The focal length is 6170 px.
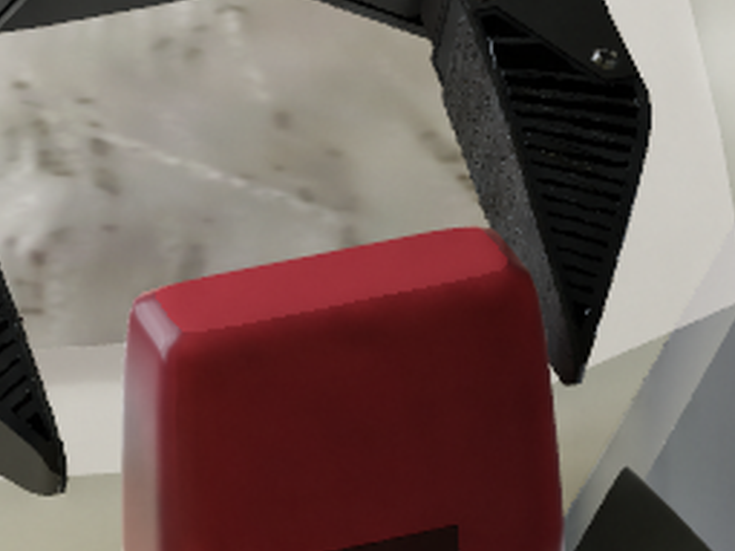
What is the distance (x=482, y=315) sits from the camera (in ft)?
3.334

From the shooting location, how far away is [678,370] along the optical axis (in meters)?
1.190

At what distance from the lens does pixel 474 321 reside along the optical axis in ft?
3.333

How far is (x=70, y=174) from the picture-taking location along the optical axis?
122.7 centimetres

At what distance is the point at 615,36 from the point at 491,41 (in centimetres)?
2.2

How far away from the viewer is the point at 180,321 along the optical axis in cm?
100.7

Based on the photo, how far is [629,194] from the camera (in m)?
1.053

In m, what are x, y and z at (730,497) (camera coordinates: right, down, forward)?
(0.134, 0.082, 2.281)

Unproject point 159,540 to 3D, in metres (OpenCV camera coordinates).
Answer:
(-0.034, 0.044, 1.017)

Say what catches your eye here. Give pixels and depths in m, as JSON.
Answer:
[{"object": "red self-inking stamp", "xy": [341, 486], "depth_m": 1.019}]

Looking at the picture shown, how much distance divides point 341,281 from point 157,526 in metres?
0.051

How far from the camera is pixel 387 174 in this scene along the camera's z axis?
1223mm

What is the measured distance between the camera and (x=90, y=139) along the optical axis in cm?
124.0

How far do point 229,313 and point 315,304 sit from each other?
0.014m
